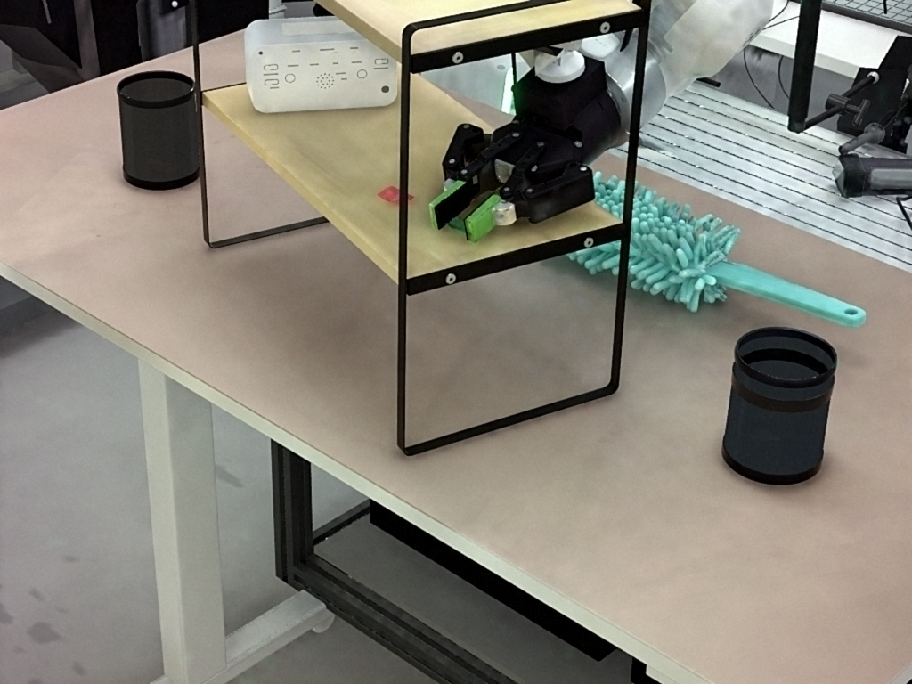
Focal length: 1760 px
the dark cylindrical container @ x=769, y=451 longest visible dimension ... 0.4 feet
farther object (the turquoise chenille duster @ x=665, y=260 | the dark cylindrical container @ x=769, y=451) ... the turquoise chenille duster
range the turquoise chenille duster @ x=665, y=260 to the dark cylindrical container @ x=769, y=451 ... 1.0 feet
